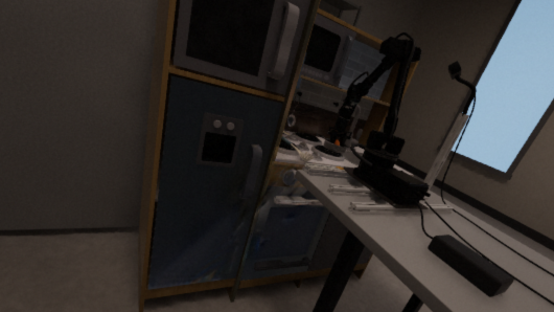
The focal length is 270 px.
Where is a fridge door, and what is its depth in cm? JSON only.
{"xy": [191, 225], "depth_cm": 80.8}
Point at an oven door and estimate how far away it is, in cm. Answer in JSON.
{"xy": [282, 250], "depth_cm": 104.7}
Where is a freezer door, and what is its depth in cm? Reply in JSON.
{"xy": [228, 19], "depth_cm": 59.9}
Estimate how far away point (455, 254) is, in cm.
49.2
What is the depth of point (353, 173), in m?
0.787
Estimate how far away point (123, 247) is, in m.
1.123
